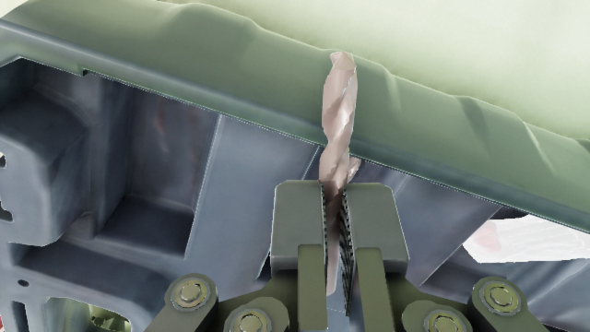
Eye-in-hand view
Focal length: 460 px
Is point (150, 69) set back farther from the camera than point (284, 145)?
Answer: no
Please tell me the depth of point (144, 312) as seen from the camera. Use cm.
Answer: approximately 15.3 cm
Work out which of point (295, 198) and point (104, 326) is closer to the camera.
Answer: point (295, 198)
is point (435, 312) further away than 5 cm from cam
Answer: yes
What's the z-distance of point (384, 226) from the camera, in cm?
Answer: approximately 7.5 cm
